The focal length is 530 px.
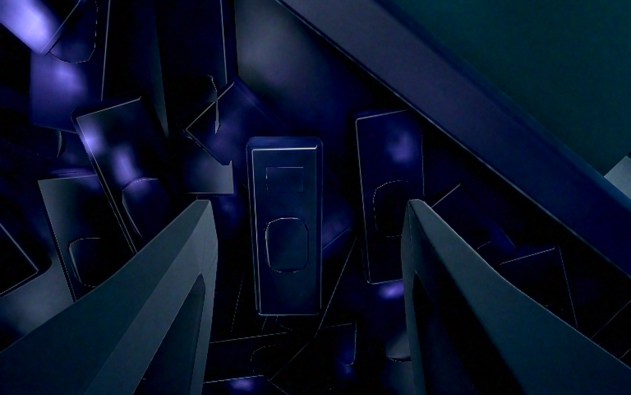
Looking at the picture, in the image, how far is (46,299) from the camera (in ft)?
0.455

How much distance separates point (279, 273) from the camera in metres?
0.123

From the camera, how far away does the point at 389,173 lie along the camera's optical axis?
121 mm

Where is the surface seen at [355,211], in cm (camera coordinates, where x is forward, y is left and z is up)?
(12.8, -1.0, -0.3)

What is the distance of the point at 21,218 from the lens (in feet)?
0.418

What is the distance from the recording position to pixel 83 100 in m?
0.110

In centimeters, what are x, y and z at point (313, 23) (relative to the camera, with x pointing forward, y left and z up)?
(10.0, 0.0, 3.3)

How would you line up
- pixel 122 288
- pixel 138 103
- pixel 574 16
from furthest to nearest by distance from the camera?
pixel 574 16
pixel 138 103
pixel 122 288

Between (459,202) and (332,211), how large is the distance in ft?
0.102

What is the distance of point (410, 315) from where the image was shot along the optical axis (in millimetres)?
102

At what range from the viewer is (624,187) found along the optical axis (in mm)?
815

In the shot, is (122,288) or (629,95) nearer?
(122,288)

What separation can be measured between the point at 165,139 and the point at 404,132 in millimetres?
53

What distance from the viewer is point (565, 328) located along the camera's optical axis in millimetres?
62

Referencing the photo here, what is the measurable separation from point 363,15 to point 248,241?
0.061 m

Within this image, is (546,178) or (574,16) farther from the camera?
(574,16)

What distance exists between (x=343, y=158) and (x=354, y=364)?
6.5 centimetres
